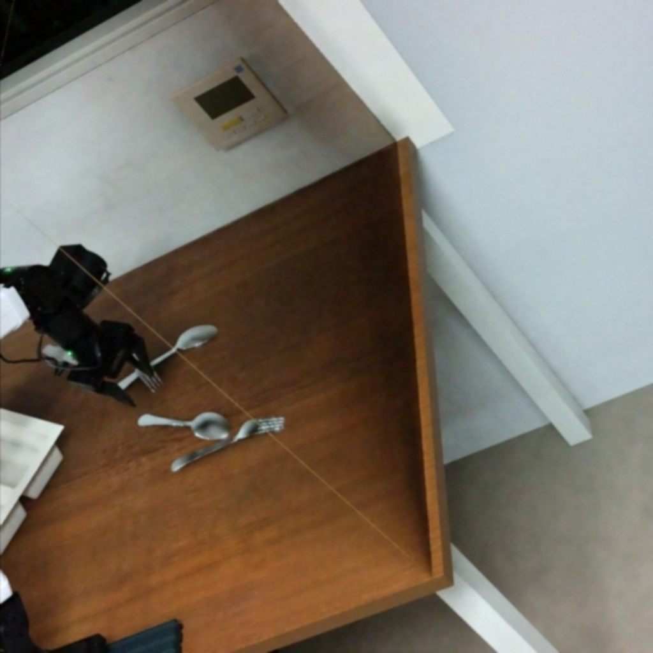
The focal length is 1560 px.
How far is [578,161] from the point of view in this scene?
243.6 cm

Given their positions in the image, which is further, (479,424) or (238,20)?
(479,424)

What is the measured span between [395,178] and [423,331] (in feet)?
1.08

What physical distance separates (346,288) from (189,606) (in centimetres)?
51.4

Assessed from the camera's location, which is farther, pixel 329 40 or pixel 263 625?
pixel 329 40

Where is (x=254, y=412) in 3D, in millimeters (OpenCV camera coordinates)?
(-101, 121, 2199)

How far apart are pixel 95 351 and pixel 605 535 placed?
3.352 feet

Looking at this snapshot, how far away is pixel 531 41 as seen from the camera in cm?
226.9

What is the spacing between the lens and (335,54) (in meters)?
2.28

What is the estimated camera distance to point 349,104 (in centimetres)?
234.4

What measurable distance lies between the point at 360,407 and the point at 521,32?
607mm

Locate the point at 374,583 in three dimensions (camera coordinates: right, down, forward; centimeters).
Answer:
(5.8, 31.0, 188.7)

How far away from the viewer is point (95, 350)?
2113mm

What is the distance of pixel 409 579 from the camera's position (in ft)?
6.10

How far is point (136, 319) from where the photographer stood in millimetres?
2495

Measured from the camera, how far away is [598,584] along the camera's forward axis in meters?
2.62

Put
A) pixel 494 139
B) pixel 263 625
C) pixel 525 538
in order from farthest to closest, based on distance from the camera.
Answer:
pixel 525 538 > pixel 494 139 > pixel 263 625
